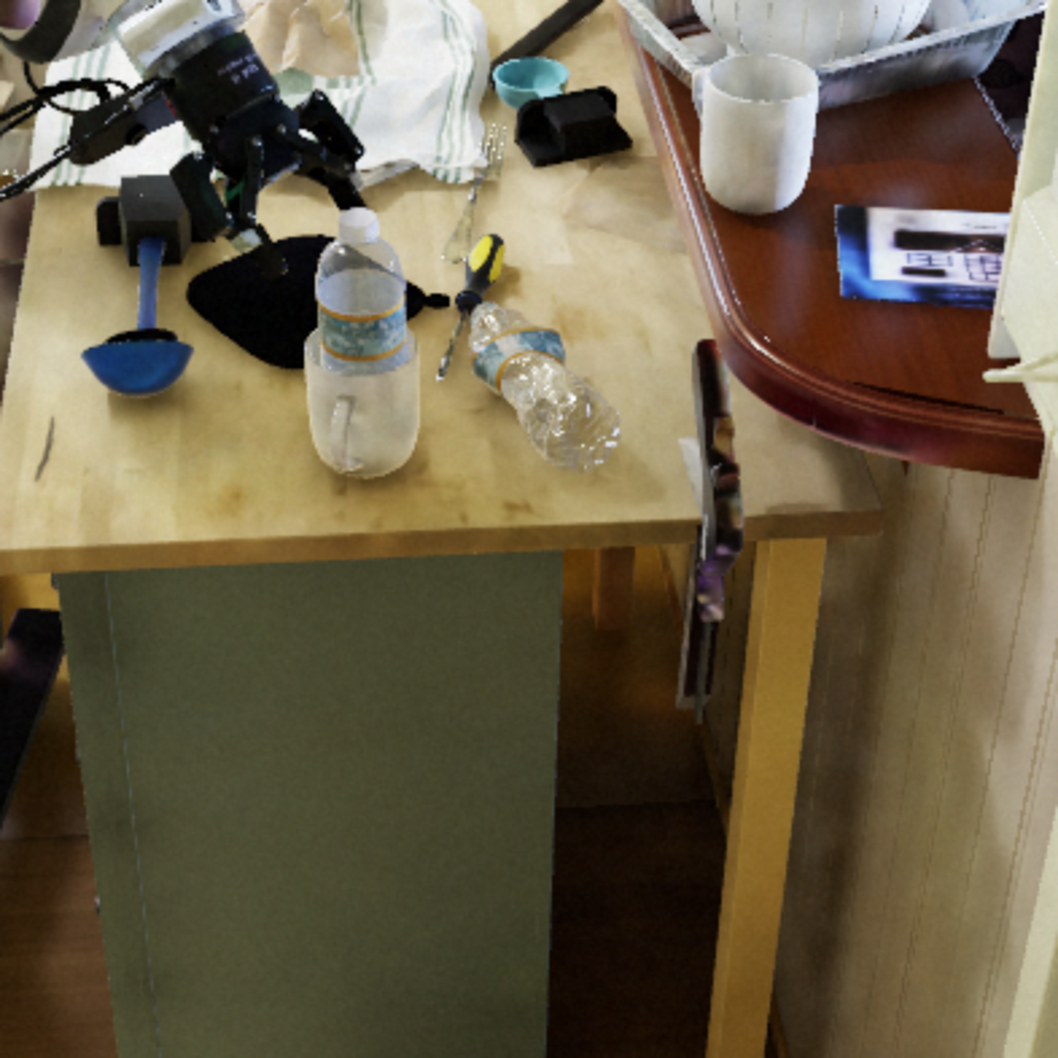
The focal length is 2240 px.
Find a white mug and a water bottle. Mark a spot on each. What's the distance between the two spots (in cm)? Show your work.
White mug: at (779, 119), depth ≈ 161.0 cm
Water bottle: at (348, 329), depth ≈ 158.3 cm
Difference in the image plane ≈ 34.3 cm
Depth difference = 161.0 - 158.3 = 2.7 cm
Distance = sqrt(difference in the image plane^2 + depth difference^2) = sqrt(34.3^2 + 2.7^2) = 34.4 cm
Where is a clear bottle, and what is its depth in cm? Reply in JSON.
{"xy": [547, 405], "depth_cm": 164.8}
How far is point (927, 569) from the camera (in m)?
1.74
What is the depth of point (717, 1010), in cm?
210.6
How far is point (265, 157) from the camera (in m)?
1.58
